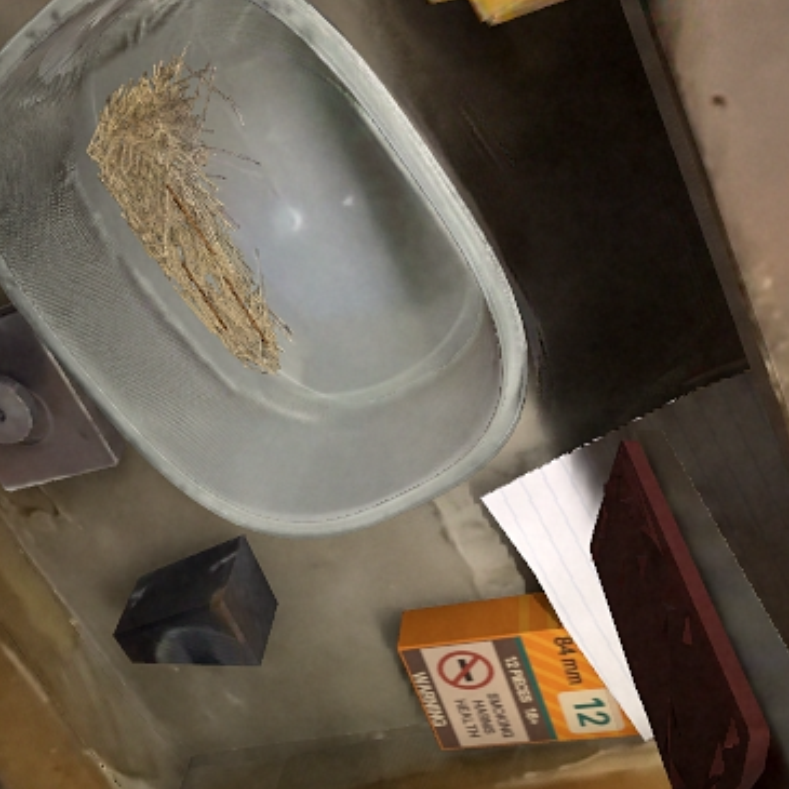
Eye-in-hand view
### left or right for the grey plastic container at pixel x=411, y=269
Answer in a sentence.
The lateral correction needed for the grey plastic container at pixel x=411, y=269 is to the right.

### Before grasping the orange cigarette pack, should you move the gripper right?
yes

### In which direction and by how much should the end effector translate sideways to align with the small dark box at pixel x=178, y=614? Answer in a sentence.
The horizontal offset in the image from the tool tip to the small dark box is 3.5 cm to the left.

